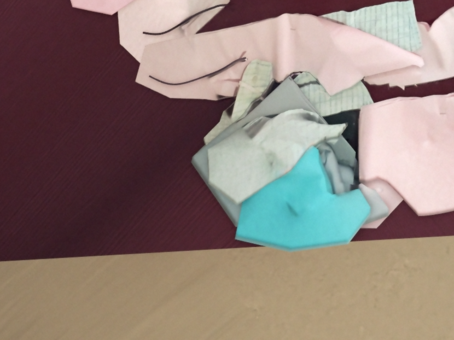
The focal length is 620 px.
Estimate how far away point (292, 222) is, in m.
1.19
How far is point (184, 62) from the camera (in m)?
1.37
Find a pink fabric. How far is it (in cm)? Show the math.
Location: (420, 132)
Endpoints: (423, 97), (440, 213)
Apparent span = √((440 - 423)² + (213 - 97)²) = 117 px
Physical span ≈ 21.5 cm
Distance = focal length × physical span / apparent span = 620 × 21.5 / 117 = 113.9 cm
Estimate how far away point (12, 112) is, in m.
1.54
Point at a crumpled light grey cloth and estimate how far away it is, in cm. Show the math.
Location: (280, 147)
Endpoints: (211, 185), (317, 113)
Apparent span = √((317 - 211)² + (185 - 113)²) = 128 px
Physical span ≈ 25.8 cm
Distance = focal length × physical span / apparent span = 620 × 25.8 / 128 = 125.0 cm
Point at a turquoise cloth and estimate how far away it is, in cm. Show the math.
Location: (332, 222)
Endpoints: (271, 182), (324, 247)
Apparent span = √((324 - 271)² + (247 - 182)²) = 84 px
Physical span ≈ 15.8 cm
Distance = focal length × physical span / apparent span = 620 × 15.8 / 84 = 116.6 cm
